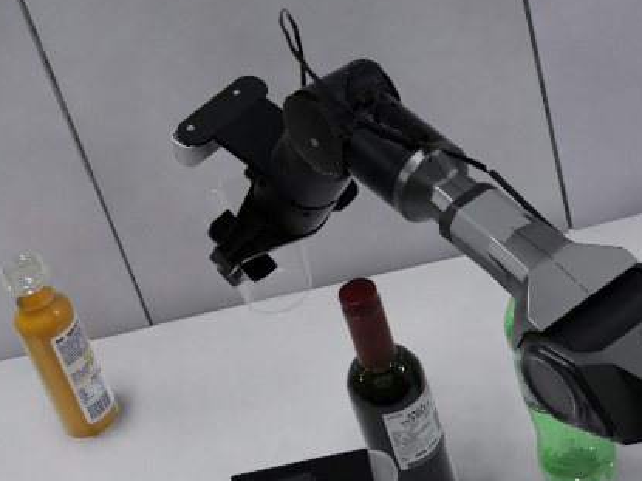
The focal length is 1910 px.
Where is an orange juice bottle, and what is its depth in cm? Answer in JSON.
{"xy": [61, 356], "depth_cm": 164.3}
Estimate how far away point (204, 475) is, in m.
1.633
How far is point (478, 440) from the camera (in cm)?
158.3
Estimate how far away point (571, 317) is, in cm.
112.7
